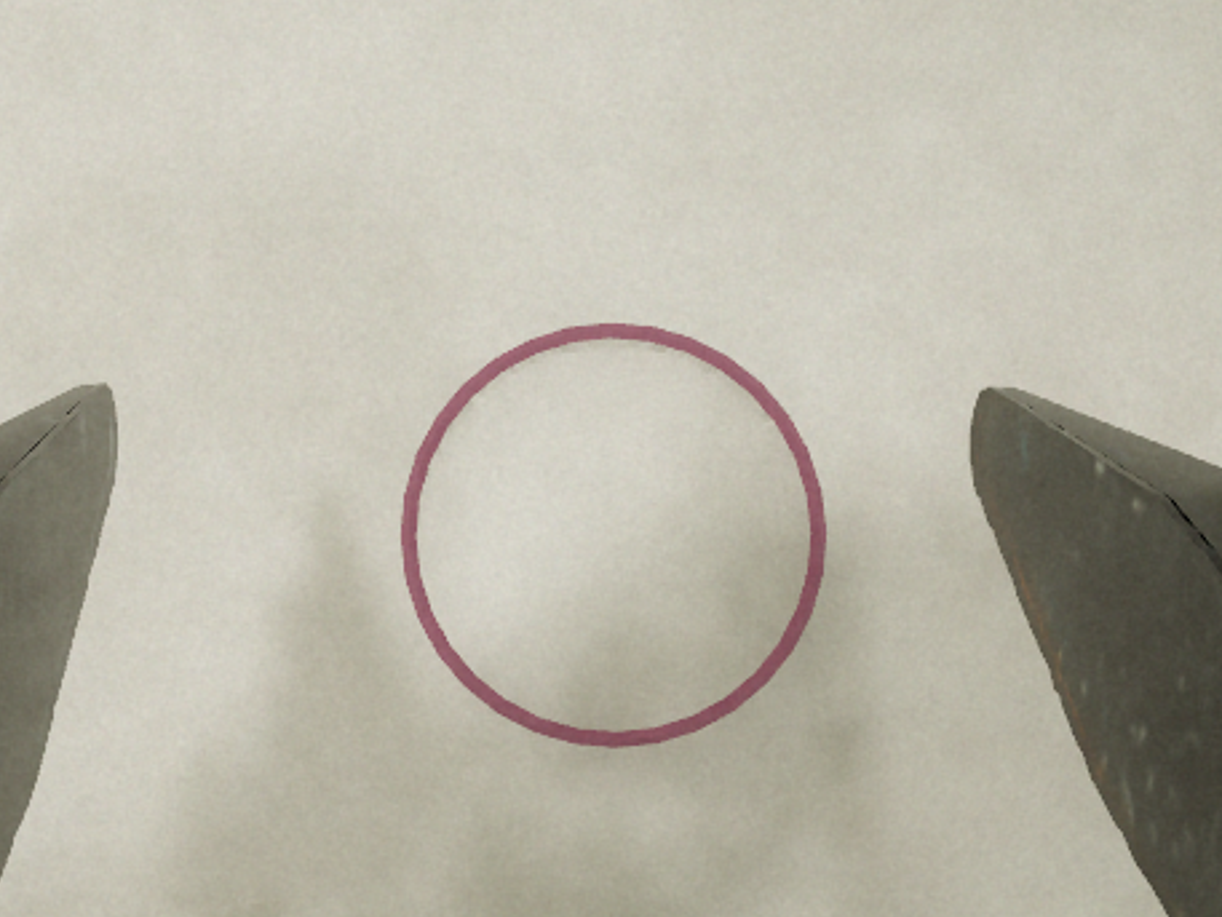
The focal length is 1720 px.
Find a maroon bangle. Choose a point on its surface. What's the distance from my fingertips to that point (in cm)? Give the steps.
Where the fingertips would meet: pixel (540, 407), depth ≈ 13.6 cm
Maroon bangle: pixel (707, 354), depth ≈ 19.4 cm
Forward = object depth - fingertip depth = 19.4 - 13.6 = 5.8 cm
Right of the fingertips ≈ 2.3 cm
Down from the fingertips ≈ -1.0 cm
Distance = √(forward² + right² + down²) = √(5.8² + 2.3² + (-1.0)²) = 6.3 cm
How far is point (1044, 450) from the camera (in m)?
0.117
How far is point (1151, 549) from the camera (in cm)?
10.0
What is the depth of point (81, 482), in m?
0.122
